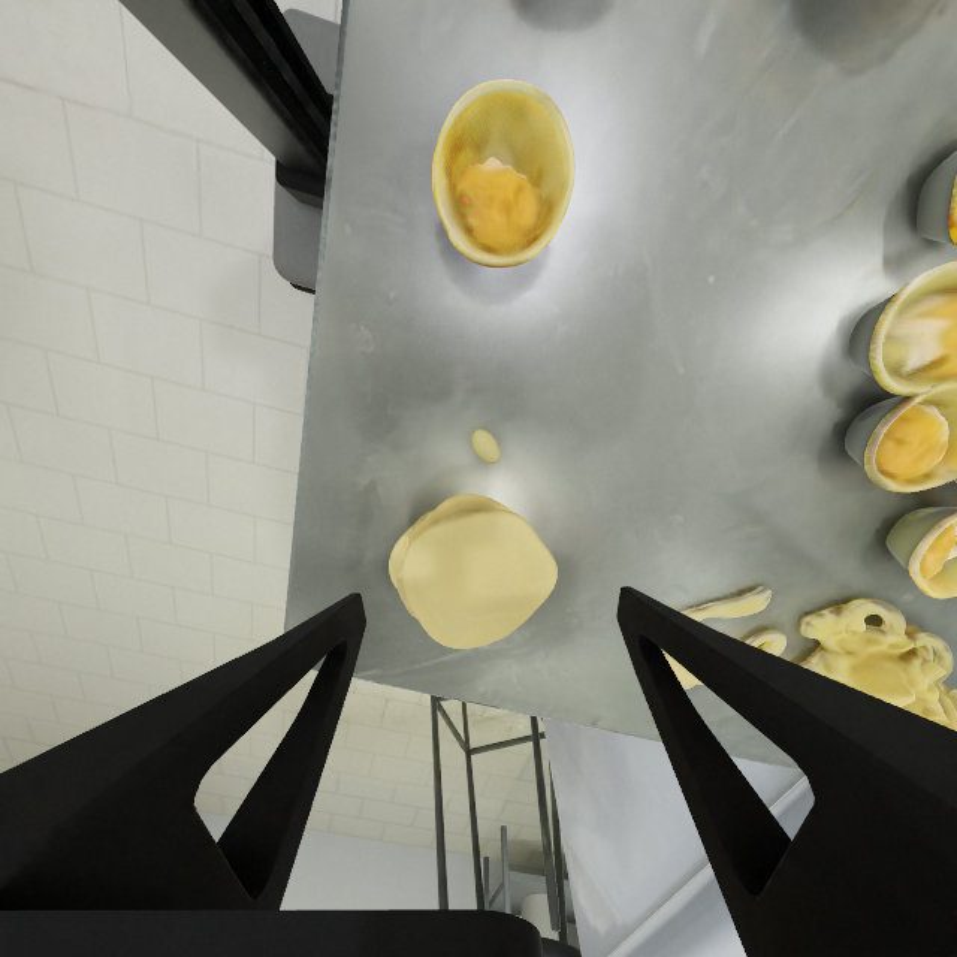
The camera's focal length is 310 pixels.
How broad is the yellow dough disc near (479,585)? Answer in metres. Roughly is fine. Use a full sentence. For the yellow dough disc near (479,585), the width is 0.08 m.
For a two-finger grasp, how wide is the orange filled dough shell near (483,213)? Answer in metres. Roughly is fine. Use a full sentence. The orange filled dough shell near (483,213) is roughly 0.05 m across.
When you look at this photo, can you tell me which of the two, the dark metal stool or the yellow dough disc near (479,585), is positioned farther away from the camera that took it? Use a full sentence. Comparing the yellow dough disc near (479,585) and the dark metal stool, the more distant object is the dark metal stool.
Now determine: the curved yellow dough strip near (755,598) or the orange filled dough shell near (483,213), which is farther from the camera? Use a full sentence. Of the curved yellow dough strip near (755,598) and the orange filled dough shell near (483,213), the one sitting further away is the curved yellow dough strip.
What's the length of the vector from the orange filled dough shell near (483,213) to the yellow dough disc near (479,585)? Answer in metres. Roughly is fine. Use a full sentence. The real-world distance between the orange filled dough shell near (483,213) and the yellow dough disc near (479,585) is approximately 0.16 m.
